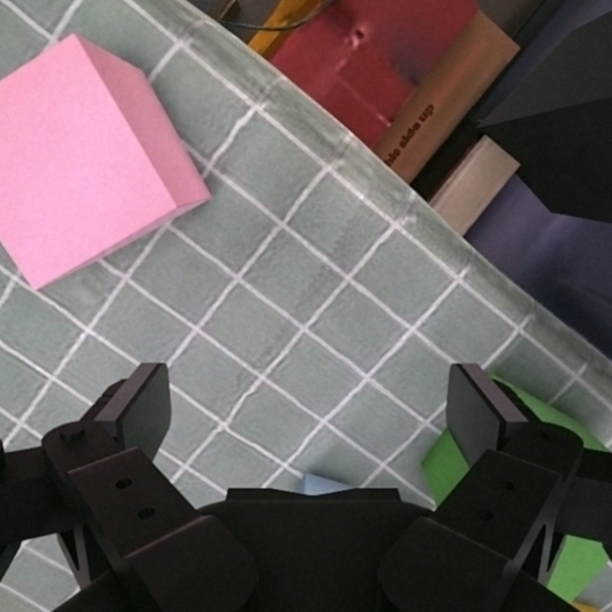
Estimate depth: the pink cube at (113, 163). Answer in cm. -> It's roughly 17.9 cm from the lens.
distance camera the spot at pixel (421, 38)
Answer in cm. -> Around 55.3 cm.
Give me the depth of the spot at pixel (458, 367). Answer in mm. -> The spot at pixel (458, 367) sits about 138 mm away.
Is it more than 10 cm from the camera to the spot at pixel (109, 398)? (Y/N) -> Y
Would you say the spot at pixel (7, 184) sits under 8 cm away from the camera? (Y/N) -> N
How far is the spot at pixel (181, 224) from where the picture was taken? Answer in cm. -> Estimated at 25.5 cm.
